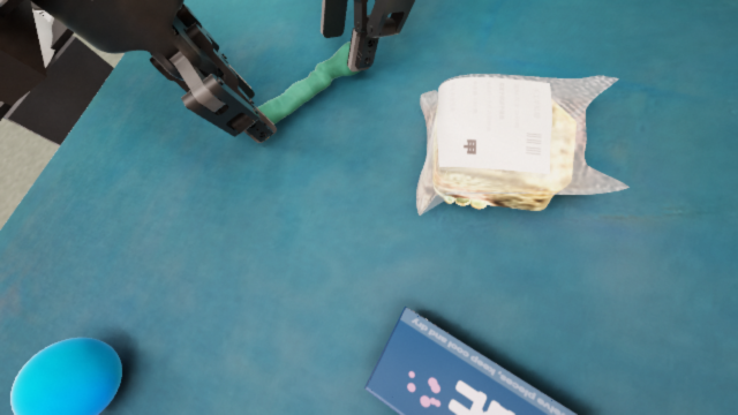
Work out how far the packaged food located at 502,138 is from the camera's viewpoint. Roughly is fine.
22 centimeters
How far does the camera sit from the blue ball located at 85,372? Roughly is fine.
25 centimeters
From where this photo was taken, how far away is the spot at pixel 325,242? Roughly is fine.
29 centimeters
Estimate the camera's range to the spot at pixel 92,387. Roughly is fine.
25 centimeters
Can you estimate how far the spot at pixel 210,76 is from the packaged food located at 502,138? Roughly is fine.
18 centimeters
